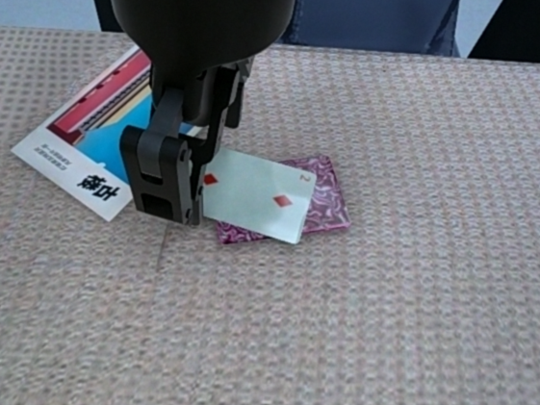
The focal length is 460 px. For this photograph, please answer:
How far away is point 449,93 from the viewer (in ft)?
1.267

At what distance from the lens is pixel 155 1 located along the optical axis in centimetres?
15.6

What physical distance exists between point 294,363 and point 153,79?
171mm

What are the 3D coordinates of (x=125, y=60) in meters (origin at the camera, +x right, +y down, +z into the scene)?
(-0.115, -0.113, 0.364)

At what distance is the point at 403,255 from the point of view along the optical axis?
306 mm

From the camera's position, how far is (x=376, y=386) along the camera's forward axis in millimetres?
261

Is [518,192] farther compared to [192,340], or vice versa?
[518,192]

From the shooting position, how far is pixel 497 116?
0.379m

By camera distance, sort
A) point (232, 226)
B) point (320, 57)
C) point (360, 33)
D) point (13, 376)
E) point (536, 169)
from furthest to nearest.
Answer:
point (360, 33), point (320, 57), point (536, 169), point (232, 226), point (13, 376)

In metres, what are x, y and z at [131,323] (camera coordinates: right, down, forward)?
(-0.081, 0.070, 0.262)

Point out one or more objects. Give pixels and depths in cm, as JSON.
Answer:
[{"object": "magenta patterned card deck", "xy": [249, 183], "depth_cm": 31.4}]

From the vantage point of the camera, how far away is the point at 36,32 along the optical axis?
373mm

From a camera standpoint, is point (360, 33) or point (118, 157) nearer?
point (118, 157)

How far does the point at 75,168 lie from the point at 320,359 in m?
0.201

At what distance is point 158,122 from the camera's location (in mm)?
184

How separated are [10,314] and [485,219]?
12.17 inches

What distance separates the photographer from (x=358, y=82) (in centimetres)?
38.2

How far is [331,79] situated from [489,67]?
0.136 metres
